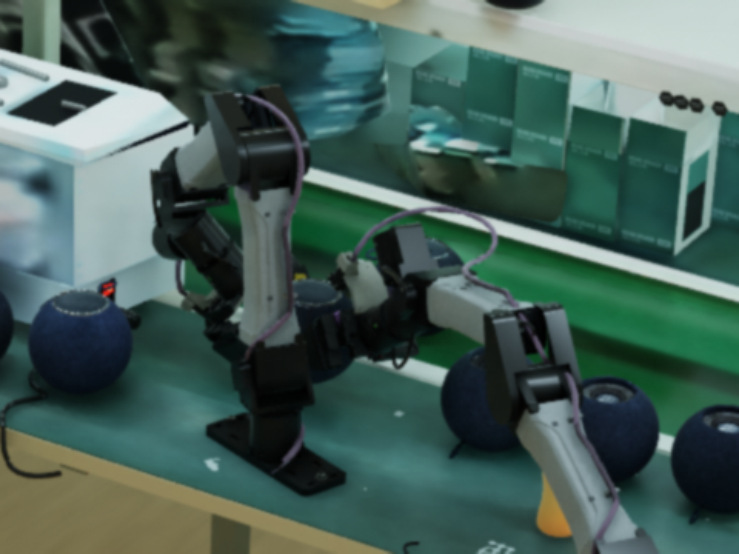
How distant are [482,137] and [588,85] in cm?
16.9

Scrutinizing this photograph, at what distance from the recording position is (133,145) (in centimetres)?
426.1

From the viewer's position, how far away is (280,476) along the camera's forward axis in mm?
4021

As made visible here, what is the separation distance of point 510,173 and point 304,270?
1.853 ft

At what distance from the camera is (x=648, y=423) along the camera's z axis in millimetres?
4022

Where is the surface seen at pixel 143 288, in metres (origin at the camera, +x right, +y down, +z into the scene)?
(-0.294, 0.015, 4.375)

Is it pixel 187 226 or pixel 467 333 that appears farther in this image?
pixel 187 226

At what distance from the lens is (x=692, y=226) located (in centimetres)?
469.4

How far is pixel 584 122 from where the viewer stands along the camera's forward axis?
4.652 m

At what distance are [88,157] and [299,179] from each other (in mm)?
355

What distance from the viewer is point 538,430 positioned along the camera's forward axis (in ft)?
12.180

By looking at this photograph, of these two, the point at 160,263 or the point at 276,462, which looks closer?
the point at 276,462

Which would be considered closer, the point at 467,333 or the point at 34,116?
the point at 467,333

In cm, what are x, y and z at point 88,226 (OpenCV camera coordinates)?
(-35.5, -6.3, 424.7)

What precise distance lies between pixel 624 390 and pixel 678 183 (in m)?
0.625

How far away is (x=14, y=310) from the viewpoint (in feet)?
14.211

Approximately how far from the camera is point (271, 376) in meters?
4.019
